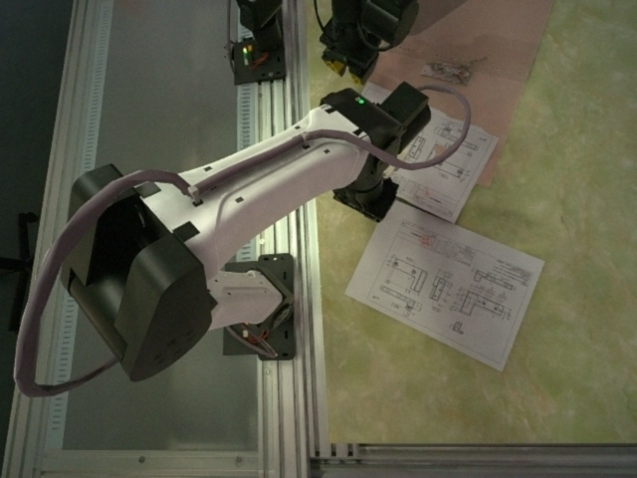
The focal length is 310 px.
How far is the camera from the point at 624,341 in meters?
0.505

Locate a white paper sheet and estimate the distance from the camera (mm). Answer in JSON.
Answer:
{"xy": [437, 293], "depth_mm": 562}

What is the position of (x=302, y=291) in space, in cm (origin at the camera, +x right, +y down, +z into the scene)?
(-3.4, 10.7, 62.6)

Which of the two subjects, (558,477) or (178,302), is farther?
(558,477)

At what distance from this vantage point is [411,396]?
53.3cm

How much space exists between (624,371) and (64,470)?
3.363ft

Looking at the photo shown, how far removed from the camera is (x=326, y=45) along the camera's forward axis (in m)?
0.525

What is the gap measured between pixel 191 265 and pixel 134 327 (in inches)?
2.20

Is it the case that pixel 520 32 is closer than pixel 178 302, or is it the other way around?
pixel 178 302

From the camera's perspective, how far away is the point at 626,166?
1.843 feet

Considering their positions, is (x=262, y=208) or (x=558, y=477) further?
(x=558, y=477)

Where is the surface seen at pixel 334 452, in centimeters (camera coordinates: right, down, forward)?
(3.0, 38.6, 55.2)

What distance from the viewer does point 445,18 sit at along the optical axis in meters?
0.682

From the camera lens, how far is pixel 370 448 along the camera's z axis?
0.569 meters

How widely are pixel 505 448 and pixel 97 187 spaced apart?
0.706 metres

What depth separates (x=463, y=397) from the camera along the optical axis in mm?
521

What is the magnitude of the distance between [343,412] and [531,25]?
2.850ft

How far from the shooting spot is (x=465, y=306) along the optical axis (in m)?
0.550
